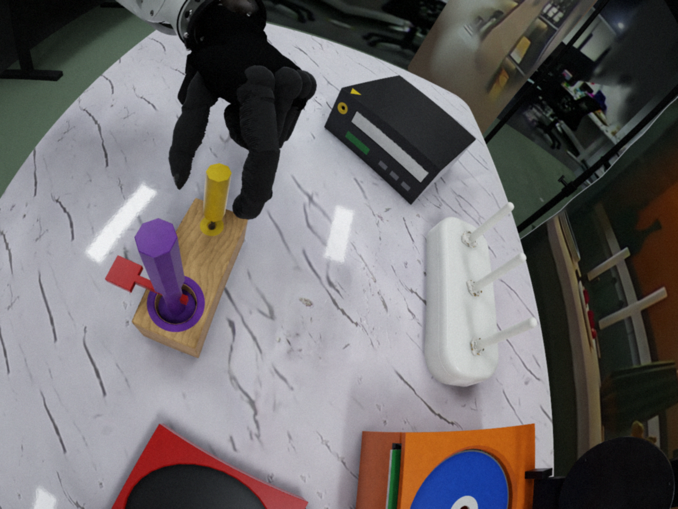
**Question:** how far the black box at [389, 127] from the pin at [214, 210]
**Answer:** Around 26.2 cm.

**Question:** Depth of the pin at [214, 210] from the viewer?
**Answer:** Around 23.1 cm.

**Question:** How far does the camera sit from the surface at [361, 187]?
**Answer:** Around 41.8 cm.

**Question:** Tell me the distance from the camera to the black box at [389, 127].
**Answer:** Around 38.5 cm.

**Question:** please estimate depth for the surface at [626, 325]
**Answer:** Around 45.1 cm.

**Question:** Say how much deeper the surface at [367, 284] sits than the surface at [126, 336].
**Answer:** Around 12.0 cm.

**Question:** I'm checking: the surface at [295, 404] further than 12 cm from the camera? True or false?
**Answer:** True.

